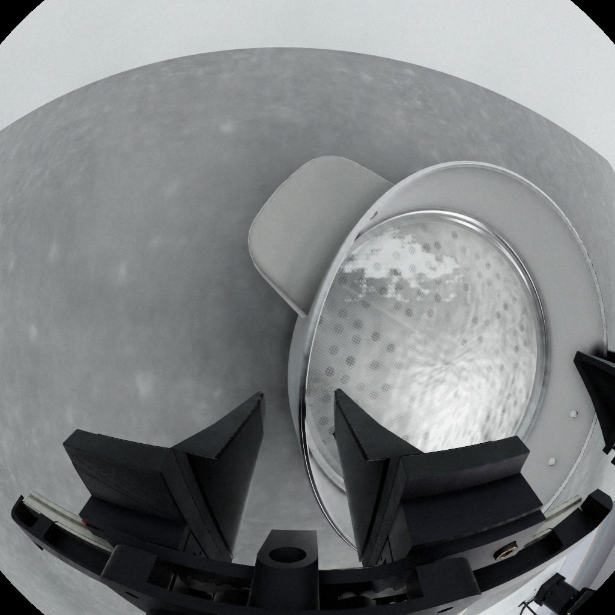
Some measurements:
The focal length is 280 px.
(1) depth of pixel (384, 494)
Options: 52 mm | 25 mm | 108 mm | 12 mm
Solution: 52 mm
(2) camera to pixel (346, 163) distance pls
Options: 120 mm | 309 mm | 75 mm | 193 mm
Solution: 120 mm
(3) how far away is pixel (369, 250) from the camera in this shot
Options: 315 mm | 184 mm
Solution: 184 mm
